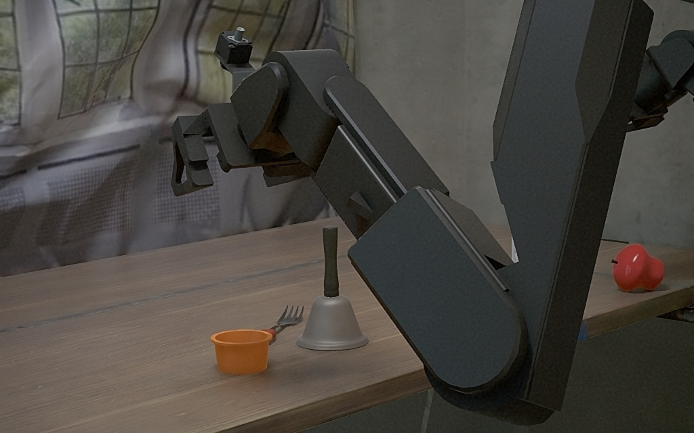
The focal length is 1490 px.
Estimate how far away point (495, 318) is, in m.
1.076
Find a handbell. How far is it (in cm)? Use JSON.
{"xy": [320, 332], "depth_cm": 155.4}
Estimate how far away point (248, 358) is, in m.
1.455
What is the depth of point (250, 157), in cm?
133.5
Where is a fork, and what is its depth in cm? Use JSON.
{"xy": [289, 323], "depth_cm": 166.9}
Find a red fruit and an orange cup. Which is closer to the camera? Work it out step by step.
Red fruit: at (641, 270), depth: about 178.9 cm
Orange cup: at (251, 344), depth: about 144.9 cm
Compare the depths: 144.9 < 178.9
Closer to the camera: orange cup
